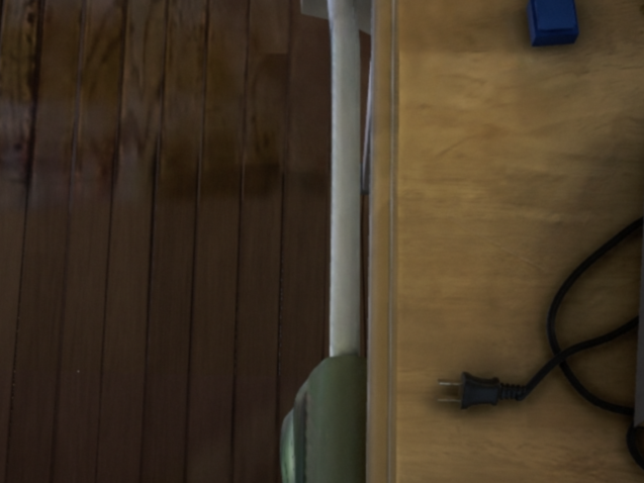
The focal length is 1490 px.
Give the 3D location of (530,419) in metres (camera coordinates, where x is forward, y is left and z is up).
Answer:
(1.020, -0.143, -0.122)

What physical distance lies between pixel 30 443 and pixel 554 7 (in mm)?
1095

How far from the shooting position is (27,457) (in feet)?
6.29

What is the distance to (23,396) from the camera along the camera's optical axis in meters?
1.94

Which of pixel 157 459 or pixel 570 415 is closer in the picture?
pixel 570 415

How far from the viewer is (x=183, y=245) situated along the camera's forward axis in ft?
6.53

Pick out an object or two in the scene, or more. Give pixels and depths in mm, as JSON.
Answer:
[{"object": "power cord", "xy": [470, 385], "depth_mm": 1000}]

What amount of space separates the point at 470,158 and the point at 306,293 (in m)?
0.92

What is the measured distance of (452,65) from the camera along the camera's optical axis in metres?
1.09

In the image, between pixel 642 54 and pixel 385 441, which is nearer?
pixel 385 441

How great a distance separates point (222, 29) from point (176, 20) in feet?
0.22

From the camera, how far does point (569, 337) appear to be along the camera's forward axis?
103.5cm

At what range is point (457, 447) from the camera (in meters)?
1.01

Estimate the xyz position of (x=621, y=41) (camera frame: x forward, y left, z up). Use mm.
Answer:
(1093, -219, 146)

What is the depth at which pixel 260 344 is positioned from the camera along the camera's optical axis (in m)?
1.96

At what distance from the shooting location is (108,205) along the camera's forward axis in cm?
200.4

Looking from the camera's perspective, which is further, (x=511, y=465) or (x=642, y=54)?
(x=642, y=54)

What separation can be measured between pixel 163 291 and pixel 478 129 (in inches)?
38.09
